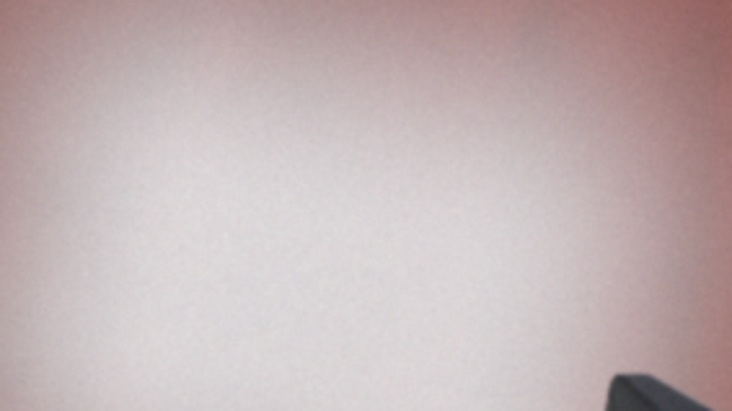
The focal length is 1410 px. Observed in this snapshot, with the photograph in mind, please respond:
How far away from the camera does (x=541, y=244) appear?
0.28 m

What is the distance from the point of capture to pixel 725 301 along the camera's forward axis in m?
0.27

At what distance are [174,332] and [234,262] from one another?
0.060 ft

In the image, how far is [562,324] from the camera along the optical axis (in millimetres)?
273

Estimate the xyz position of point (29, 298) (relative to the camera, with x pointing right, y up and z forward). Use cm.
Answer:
(-6.7, -1.9, 27.8)

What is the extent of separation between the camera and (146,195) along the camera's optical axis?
28.3 cm

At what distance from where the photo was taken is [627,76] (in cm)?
28.7

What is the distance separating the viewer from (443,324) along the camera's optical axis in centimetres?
27.4

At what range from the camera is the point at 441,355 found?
10.71 inches

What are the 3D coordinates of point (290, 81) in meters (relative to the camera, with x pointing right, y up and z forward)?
(-0.015, 0.025, 0.289)

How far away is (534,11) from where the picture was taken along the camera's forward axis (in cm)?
29.1

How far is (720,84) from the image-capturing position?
0.29 m

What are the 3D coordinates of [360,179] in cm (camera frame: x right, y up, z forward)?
(-0.1, 0.5, 28.3)

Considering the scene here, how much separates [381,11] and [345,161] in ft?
0.11

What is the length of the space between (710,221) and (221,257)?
94 mm
